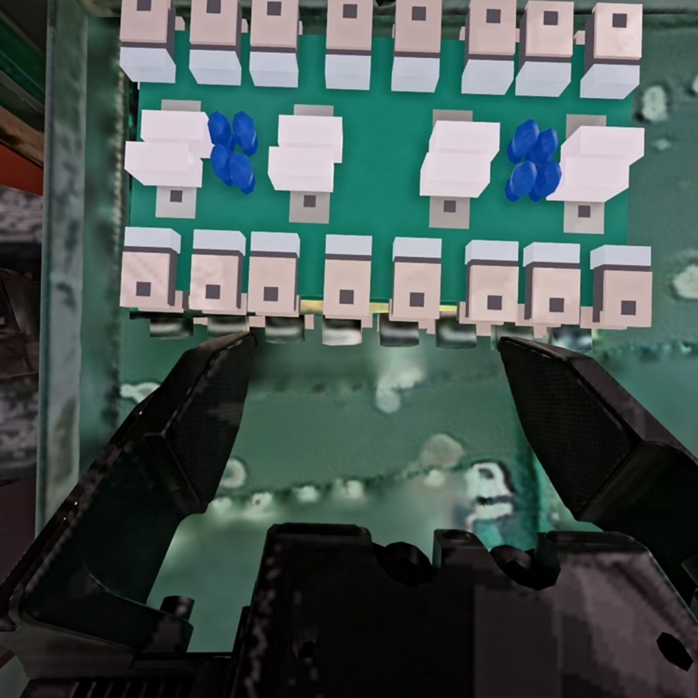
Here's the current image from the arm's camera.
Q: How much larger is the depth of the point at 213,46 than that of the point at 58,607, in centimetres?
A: 6.0
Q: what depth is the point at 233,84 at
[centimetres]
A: 10.4
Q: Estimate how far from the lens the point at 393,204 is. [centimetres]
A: 10.4
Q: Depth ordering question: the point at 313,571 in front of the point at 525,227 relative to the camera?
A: yes
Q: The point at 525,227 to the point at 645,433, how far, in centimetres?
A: 7.3
